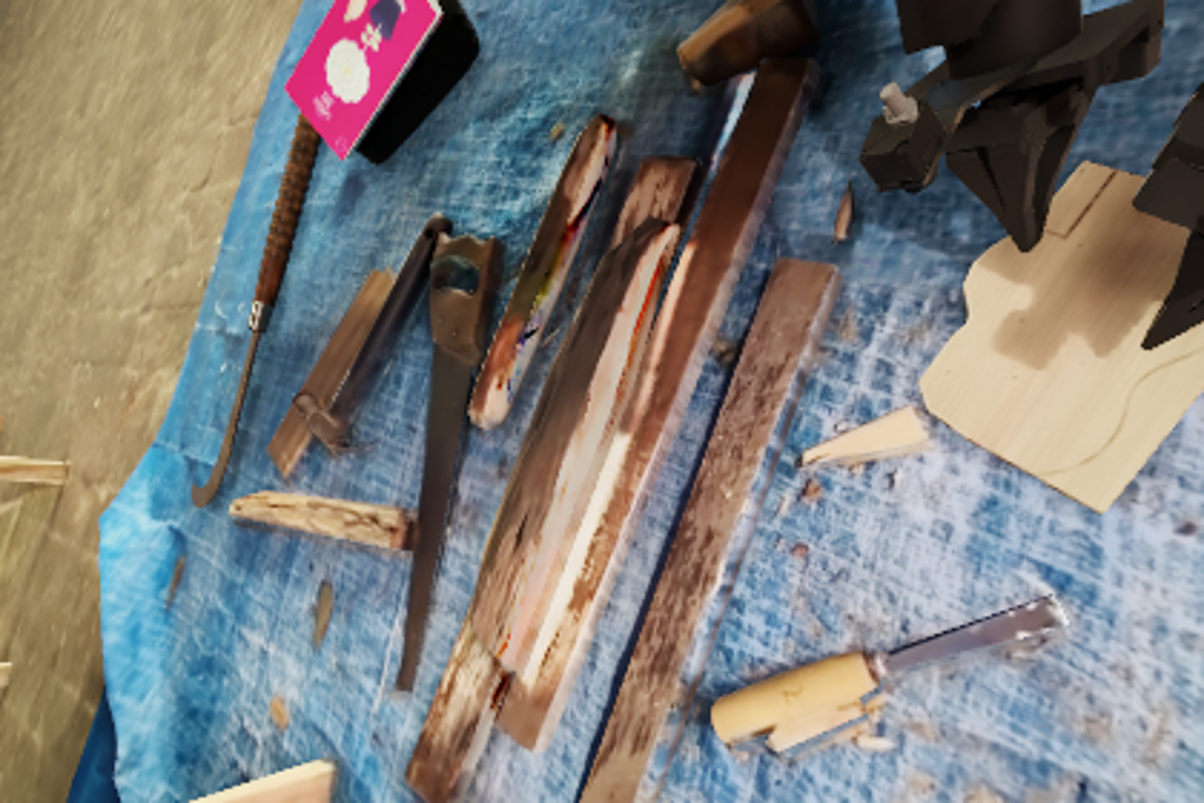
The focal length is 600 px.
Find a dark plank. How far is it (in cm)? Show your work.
Position in the image: (683, 302)
Edge pixels: (517, 742), (795, 57)
Apparent size = sqrt((795 - 517)^2 + (742 - 57)^2) = 739 px
True size ≈ 60.7 cm
Depth = focal length * true size / apparent size = 600 * 60.7 / 739 = 49.3 cm
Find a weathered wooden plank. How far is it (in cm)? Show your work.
Position in the image: (560, 460)
Edge pixels: (490, 648), (652, 215)
Apparent size = sqrt((652 - 490)^2 + (648 - 215)^2) = 462 px
True size ≈ 38.6 cm
Depth = focal length * true size / apparent size = 600 * 38.6 / 462 = 50.1 cm
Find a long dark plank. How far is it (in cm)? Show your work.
Position in the image: (738, 468)
Edge pixels: (639, 634), (707, 658)
Apparent size = sqrt((707 - 639)^2 + (658 - 634)^2) = 72 px
True size ≈ 5.7 cm
Depth = focal length * true size / apparent size = 600 * 5.7 / 72 = 47.5 cm
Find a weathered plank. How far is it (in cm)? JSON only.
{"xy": [451, 738], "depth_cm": 54.2}
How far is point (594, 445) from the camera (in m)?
0.493
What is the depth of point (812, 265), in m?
0.446
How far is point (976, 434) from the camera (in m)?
0.380
